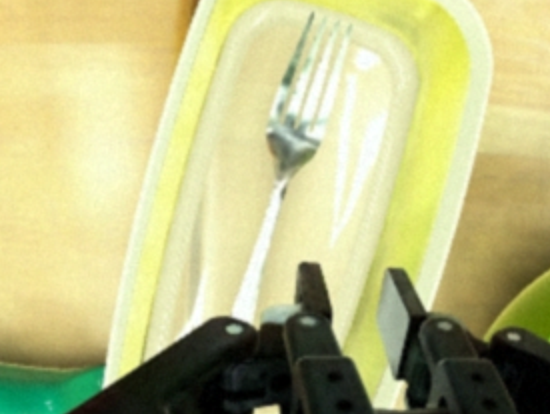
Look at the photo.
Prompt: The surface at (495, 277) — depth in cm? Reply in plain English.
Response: Looking through the camera, the surface at (495, 277) is about 26.0 centimeters away.

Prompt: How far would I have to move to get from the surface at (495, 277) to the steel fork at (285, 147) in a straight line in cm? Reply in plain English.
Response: Measured in 3D, the distance from the surface at (495, 277) to the steel fork at (285, 147) is 13.6 centimeters.

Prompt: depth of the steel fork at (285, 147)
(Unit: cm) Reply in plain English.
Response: In camera coordinates, the steel fork at (285, 147) has a depth of 23.8 centimeters.

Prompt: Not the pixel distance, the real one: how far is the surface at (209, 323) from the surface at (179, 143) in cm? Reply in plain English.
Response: The Euclidean distance from the surface at (209, 323) to the surface at (179, 143) measures 10.3 centimeters.

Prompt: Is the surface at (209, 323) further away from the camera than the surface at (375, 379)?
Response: No

